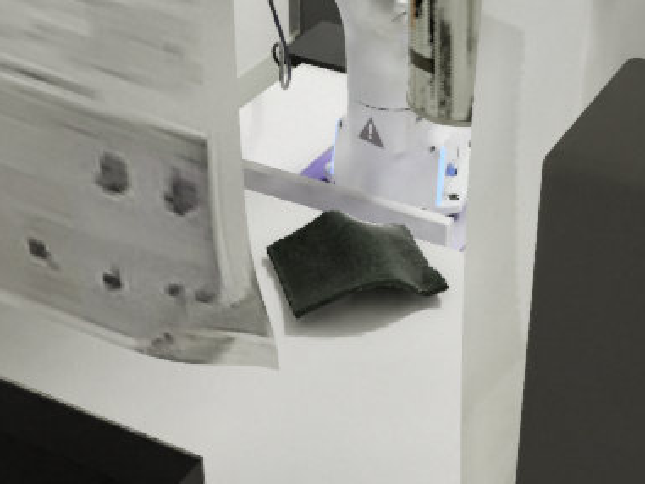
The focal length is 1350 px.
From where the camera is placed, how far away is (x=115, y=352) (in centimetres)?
114.3

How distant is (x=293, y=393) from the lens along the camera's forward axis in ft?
3.597

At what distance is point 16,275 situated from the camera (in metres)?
0.669

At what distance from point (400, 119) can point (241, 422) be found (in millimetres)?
577

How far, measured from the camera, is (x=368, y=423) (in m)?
1.065

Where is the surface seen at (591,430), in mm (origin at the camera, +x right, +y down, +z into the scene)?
(107, 75, 539)

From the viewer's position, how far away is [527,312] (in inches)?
23.83

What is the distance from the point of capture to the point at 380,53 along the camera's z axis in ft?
4.936

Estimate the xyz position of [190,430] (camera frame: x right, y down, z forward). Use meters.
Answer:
(-0.103, 0.146, 1.060)

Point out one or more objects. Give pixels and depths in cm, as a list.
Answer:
- black rectangular box (104, 471): 65.9 cm
- dark green cloth (359, 251): 120.3 cm

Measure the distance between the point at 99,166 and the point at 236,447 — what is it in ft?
1.584

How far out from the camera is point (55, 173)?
618 millimetres

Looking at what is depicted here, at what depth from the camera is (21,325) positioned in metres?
1.176

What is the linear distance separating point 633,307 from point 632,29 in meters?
0.145
